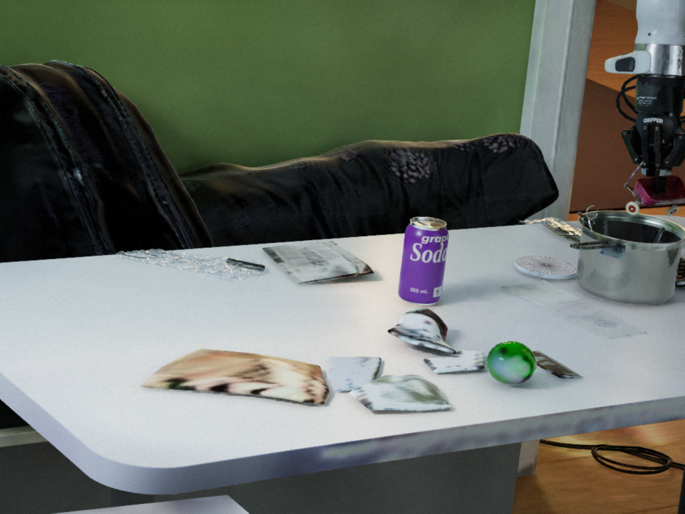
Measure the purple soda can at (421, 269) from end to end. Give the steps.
Actual size ≈ 13.3 cm
Edge pixels: (418, 304), (428, 217)
Apparent size = √((428 - 418)² + (304 - 217)²) = 88 px
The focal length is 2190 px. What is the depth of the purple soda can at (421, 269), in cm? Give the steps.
Distance from the camera = focal length · actual size / apparent size = 2190 · 13.3 / 88 = 331.0 cm
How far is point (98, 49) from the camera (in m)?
3.907
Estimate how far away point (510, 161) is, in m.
4.171
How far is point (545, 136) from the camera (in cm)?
441.7
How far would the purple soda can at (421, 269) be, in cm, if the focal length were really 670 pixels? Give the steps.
Distance from the camera = focal length · actual size / apparent size = 670 · 13.3 / 88 = 101.3 cm
